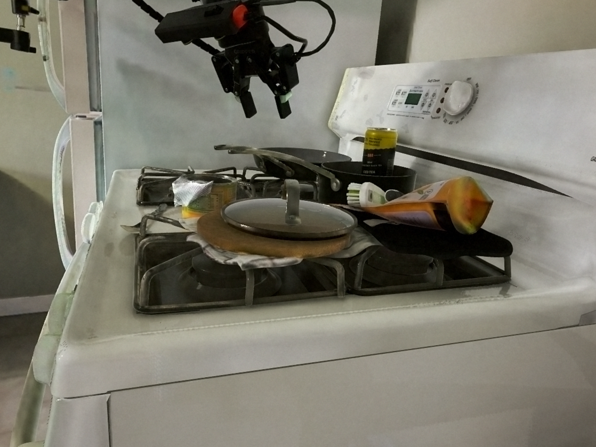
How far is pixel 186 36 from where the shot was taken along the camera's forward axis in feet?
1.785

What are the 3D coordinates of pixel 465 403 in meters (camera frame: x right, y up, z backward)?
(0.172, -0.185, -0.460)

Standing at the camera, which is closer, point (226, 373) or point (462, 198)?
point (226, 373)

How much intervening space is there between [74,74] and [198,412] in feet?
2.780

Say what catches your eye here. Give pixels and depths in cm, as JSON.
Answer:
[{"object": "white cloth", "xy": [223, 255], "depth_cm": 45.2}, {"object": "stove grate", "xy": [139, 300], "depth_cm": 41.0}]

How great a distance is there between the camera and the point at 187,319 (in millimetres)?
398

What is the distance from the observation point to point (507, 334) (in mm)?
451

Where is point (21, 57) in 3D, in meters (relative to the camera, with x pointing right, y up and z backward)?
(-1.173, 0.704, -1.816)

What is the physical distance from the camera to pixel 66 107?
0.946 m

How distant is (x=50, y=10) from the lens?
1810 mm

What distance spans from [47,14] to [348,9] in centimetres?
68.9

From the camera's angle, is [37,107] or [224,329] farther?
[37,107]

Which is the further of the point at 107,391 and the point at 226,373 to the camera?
the point at 226,373

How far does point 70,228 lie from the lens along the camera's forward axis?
2.088 m

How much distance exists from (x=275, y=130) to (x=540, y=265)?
28.33 inches

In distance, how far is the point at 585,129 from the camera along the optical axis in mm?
497

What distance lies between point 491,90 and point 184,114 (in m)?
0.677

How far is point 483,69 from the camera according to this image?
66.5 cm
